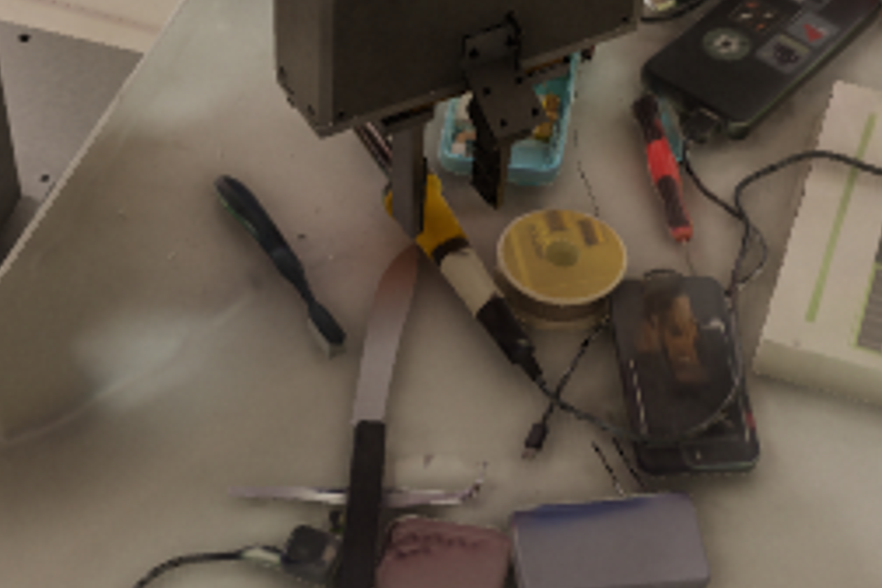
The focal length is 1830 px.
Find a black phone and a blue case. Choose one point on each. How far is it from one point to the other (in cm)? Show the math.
Black phone: pixel (680, 362), depth ≈ 87.1 cm
Blue case: pixel (673, 561), depth ≈ 81.2 cm
Offset in the image plane ≈ 9.6 cm
Depth offset = 87.1 − 81.2 = 5.9 cm
Straight-line distance = √(offset in the image plane² + depth offset²) = √(9.6² + 5.9²) = 11.3 cm
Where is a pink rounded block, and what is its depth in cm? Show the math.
Location: (414, 582)
Opposite edges: (378, 558), (506, 576)
Span in pixels = √((506 − 378)² + (576 − 558)²) = 129 px
Actual span ≈ 5.7 cm
Depth = focal length × actual span / span in pixels = 1830 × 5.7 / 129 = 80.9 cm
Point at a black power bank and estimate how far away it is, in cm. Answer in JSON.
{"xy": [810, 26], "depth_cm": 101.3}
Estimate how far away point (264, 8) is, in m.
1.031
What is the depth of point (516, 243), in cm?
90.5
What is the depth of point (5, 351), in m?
0.885
